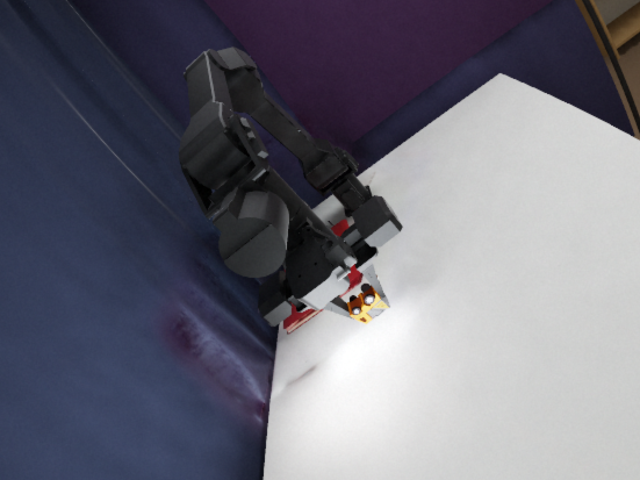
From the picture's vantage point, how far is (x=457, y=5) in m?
0.80

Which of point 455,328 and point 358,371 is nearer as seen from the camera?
point 455,328

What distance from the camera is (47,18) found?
0.66 m

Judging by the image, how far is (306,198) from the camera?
3.426ft

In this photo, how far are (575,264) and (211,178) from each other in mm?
372

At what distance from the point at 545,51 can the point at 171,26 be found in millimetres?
868

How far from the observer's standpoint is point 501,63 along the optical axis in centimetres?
86.6

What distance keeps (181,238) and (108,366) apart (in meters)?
0.30

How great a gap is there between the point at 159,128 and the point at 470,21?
713mm

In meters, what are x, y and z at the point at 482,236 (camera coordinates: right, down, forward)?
(0.206, -0.003, 0.518)

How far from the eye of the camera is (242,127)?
0.39m

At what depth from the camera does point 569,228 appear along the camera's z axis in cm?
41.6

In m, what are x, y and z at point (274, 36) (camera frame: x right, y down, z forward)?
(-0.103, -0.432, 0.842)

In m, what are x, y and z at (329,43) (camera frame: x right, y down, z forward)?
(0.015, -0.418, 0.849)

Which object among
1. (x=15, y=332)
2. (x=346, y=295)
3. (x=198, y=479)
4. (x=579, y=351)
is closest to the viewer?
(x=579, y=351)

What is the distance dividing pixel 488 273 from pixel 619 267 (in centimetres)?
15.8

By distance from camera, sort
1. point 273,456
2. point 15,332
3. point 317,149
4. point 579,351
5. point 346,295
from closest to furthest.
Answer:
1. point 579,351
2. point 15,332
3. point 273,456
4. point 346,295
5. point 317,149

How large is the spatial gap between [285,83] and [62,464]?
81.7cm

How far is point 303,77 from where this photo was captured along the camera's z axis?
2.912 feet

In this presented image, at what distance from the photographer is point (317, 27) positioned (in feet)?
2.73

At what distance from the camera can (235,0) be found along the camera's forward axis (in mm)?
802

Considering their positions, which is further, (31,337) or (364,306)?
(364,306)

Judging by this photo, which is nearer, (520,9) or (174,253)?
(174,253)
